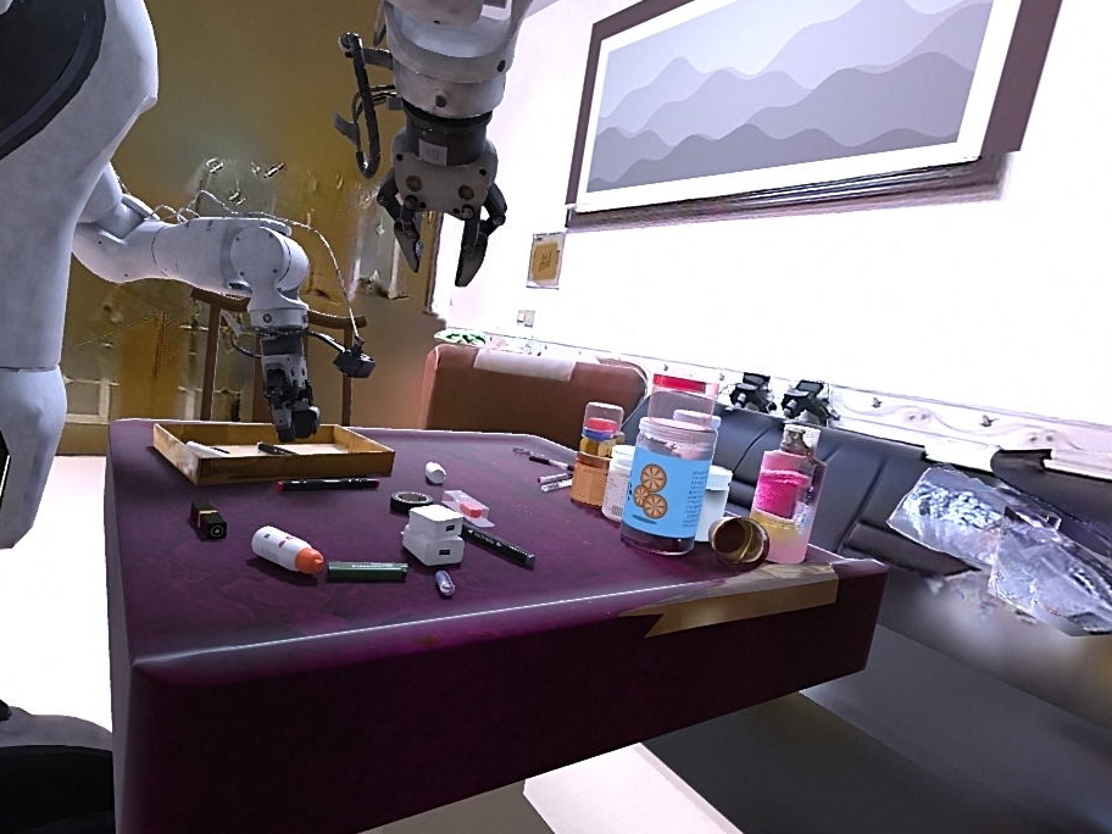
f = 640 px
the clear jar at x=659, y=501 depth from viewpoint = 33 inches
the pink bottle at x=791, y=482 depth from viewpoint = 35 inches
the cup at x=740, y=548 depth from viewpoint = 36 inches
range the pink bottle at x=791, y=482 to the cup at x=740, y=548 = 5 inches
